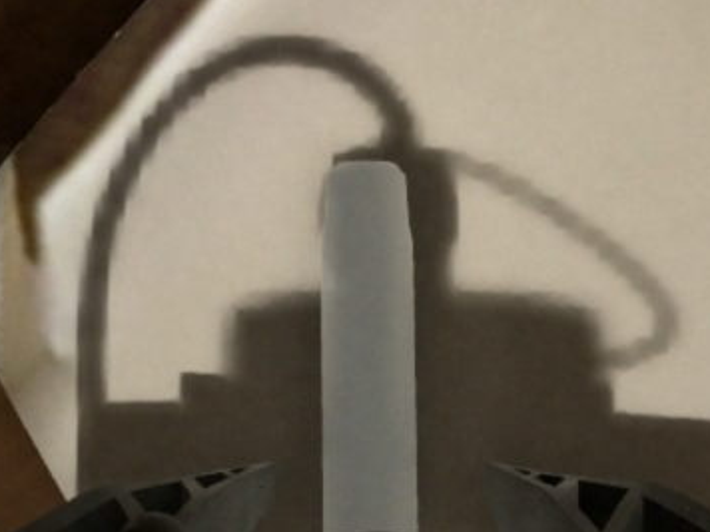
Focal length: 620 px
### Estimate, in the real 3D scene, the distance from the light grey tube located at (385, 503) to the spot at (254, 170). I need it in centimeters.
That's roughly 7.9 centimeters.

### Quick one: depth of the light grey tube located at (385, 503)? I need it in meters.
Maybe 0.117 meters.

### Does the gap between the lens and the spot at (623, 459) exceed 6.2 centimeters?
yep

